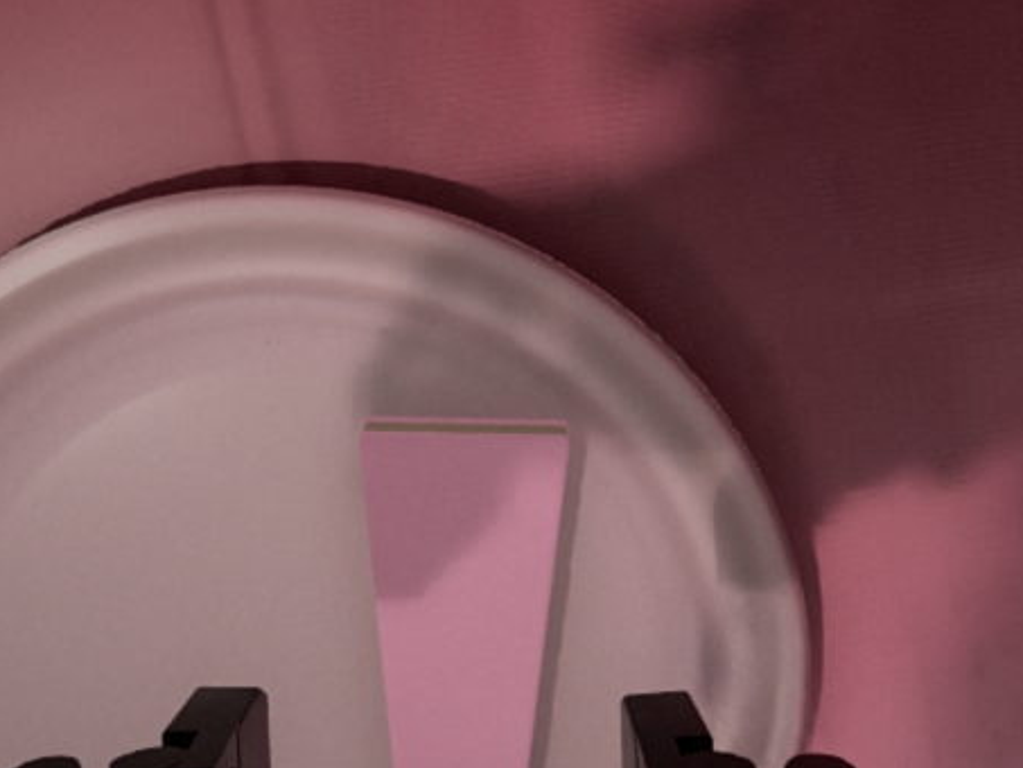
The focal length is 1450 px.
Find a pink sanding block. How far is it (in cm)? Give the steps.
Pixel: (488, 570)
Endpoints: (377, 622), (545, 622)
Size in pixels = 545 - 377 = 168 px
Actual size ≈ 2.5 cm
Distance = focal length · actual size / size in pixels = 1450 · 2.5 / 168 = 21.6 cm
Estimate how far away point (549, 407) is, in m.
0.21
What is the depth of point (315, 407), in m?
0.21
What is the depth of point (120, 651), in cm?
22.4
